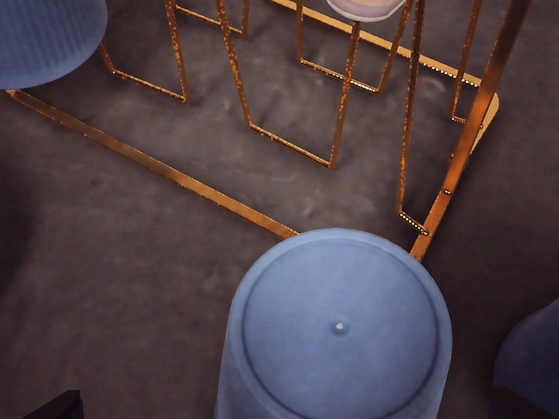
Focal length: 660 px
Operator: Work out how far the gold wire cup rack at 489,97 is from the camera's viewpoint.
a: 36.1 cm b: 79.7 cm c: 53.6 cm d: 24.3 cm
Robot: d
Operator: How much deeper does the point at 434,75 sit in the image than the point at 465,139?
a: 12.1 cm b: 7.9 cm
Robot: b
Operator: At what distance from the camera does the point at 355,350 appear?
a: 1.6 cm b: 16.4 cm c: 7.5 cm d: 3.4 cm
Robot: b
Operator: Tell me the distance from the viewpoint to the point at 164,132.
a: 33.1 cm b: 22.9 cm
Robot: a
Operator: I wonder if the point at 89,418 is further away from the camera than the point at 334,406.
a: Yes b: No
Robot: a
